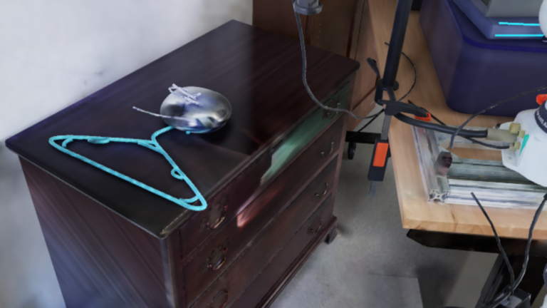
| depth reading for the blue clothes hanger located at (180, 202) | 104.3 cm |
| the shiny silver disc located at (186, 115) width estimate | 16.5 cm |
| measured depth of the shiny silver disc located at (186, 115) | 121.7 cm |
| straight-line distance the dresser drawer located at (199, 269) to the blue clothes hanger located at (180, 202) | 22.6 cm |
